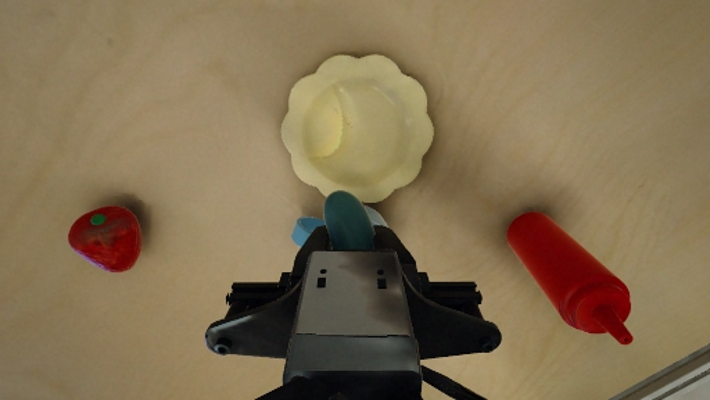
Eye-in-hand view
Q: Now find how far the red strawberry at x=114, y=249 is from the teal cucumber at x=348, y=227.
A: Taking depth into account, the teal cucumber at x=348, y=227 and the red strawberry at x=114, y=249 are 17.2 centimeters apart.
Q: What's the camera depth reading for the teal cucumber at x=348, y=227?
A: The teal cucumber at x=348, y=227 appears at a camera distance of 15.6 centimeters.
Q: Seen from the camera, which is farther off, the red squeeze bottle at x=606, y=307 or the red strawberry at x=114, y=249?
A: Given the red squeeze bottle at x=606, y=307 and the red strawberry at x=114, y=249, the farther one from the lens is the red strawberry.
